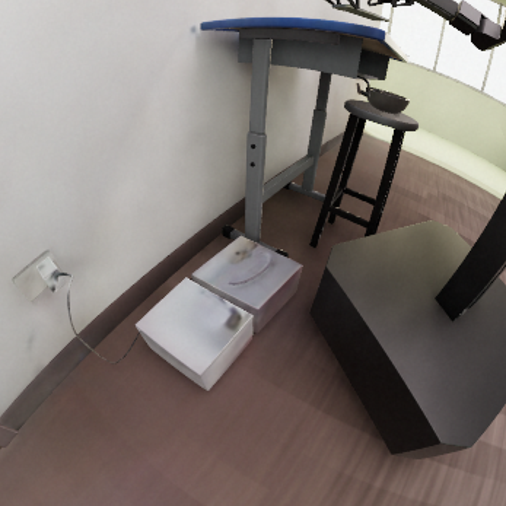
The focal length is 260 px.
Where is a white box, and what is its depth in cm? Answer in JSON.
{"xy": [222, 336], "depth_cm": 61.4}
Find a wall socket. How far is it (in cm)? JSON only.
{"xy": [44, 271], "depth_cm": 41.5}
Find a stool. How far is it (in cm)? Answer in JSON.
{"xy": [352, 105], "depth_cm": 64.1}
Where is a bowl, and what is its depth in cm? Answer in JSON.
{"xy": [388, 101], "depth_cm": 59.1}
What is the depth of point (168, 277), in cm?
88.9
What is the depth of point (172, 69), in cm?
50.4
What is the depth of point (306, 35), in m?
0.43
